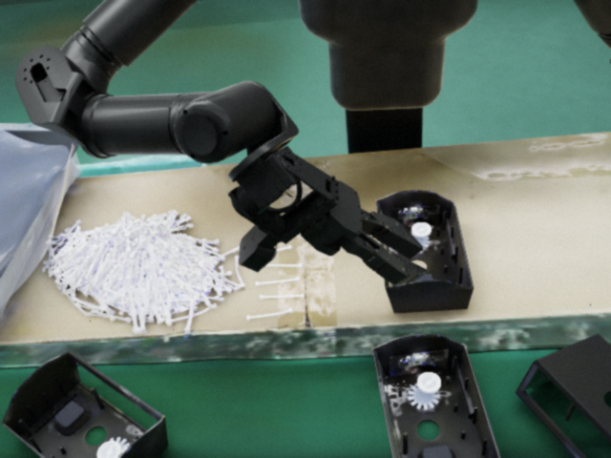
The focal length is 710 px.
Estimate how far from the lens the surface at (600, 346) is.
A: 614 mm
B: 923 mm
Answer: B
Does the camera see the surface at (540, 394) at a greater distance than the surface at (537, 242)?
A: Yes
B: No
Answer: B
How far are the surface at (558, 212) and the surface at (540, 394) from each other?
A: 637 mm
B: 202 mm
C: 1131 mm
D: 359 mm
Answer: D
Relative to the surface at (338, 361), how far back does the surface at (558, 212) sit?
A: 1023 mm
B: 554 mm
C: 300 mm
D: 163 mm
Answer: D
How far does the surface at (415, 112) lie from the point of view of this shot?
A: 1371 mm
B: 2514 mm
Answer: A
distance from camera to the surface at (130, 266)?
A: 2293 mm
B: 1123 mm
C: 550 mm
D: 269 mm
Answer: B
